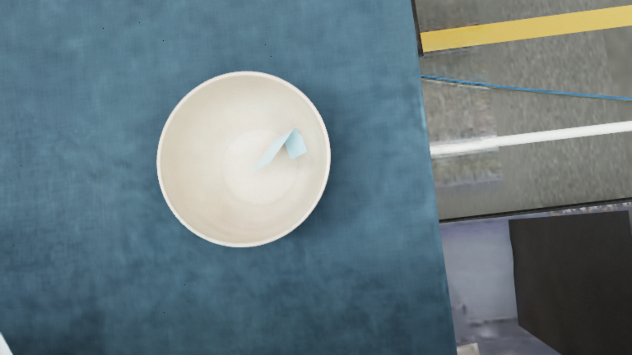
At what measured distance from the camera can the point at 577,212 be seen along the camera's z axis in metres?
0.718

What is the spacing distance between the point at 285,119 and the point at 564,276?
0.318 m

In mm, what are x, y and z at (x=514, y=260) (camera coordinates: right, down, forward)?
(262, 110, 674)

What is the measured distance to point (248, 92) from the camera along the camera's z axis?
0.365m

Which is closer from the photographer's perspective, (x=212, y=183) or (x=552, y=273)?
(x=212, y=183)

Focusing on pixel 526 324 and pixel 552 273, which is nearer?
pixel 552 273

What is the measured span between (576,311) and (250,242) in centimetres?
32.4

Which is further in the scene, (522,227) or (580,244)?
(522,227)

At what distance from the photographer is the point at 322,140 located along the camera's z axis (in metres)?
0.340

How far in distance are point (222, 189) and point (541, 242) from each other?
0.364 metres

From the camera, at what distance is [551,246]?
524mm

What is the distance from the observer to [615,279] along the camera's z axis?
385 millimetres

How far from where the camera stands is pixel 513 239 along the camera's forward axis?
26.56 inches

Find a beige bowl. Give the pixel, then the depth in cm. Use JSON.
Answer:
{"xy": [266, 106], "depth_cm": 37.7}

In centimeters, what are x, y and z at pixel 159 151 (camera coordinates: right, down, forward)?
(-10.5, -1.7, 34.3)

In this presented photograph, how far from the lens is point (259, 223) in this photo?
37.0 centimetres

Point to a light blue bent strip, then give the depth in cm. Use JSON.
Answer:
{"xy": [295, 145], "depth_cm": 38.1}

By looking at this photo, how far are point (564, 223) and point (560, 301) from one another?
0.084 m

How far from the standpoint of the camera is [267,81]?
34.6 cm
